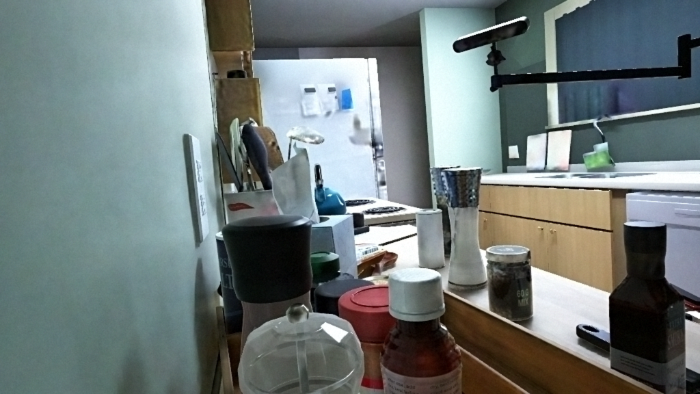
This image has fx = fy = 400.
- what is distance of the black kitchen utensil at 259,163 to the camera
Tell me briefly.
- It's roughly 716mm from the lens.
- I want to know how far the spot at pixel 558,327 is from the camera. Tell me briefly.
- Roughly 477mm.
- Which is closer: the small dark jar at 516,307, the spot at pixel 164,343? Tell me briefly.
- The closer one is the spot at pixel 164,343.
